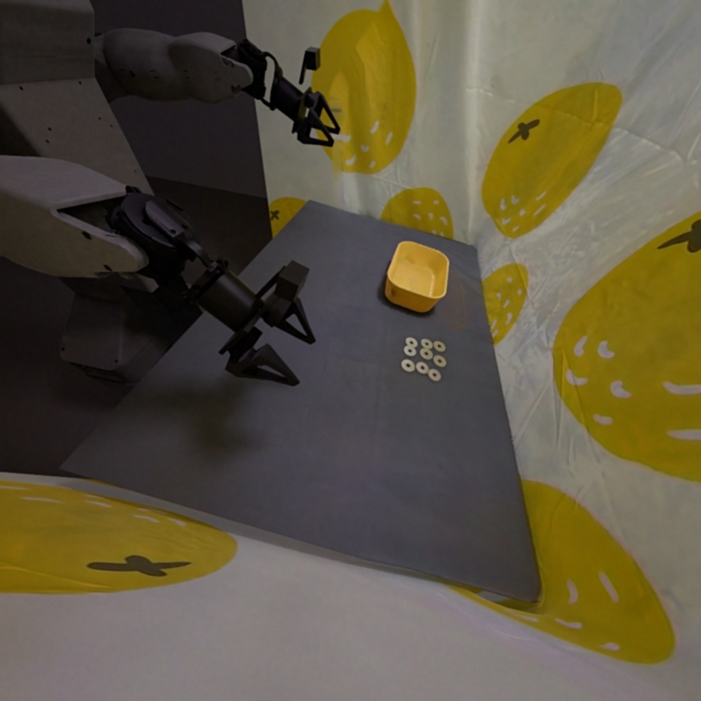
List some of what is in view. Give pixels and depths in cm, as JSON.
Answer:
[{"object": "yellow storage box", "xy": [426, 287], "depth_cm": 67.7}]

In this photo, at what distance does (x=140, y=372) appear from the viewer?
834 mm

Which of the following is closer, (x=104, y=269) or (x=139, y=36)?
(x=104, y=269)

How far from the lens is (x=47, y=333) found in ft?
3.739

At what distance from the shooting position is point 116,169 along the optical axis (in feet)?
1.544

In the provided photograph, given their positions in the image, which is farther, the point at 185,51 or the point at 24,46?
the point at 185,51

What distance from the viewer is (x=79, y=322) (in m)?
0.748

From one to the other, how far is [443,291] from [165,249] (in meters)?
0.576

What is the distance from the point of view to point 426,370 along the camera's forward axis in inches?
19.62

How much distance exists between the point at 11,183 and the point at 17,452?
4.479 ft

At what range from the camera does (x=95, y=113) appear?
1.372 feet

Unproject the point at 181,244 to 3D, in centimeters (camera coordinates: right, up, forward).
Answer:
(-16.9, 10.7, 21.5)

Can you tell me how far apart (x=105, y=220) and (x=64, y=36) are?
1.295 ft

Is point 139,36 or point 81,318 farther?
point 81,318

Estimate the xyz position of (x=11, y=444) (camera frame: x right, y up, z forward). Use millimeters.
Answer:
(-1370, -380, 868)

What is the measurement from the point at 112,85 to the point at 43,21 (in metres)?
0.308

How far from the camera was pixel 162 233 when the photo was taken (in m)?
0.209

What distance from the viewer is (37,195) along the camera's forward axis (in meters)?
0.180
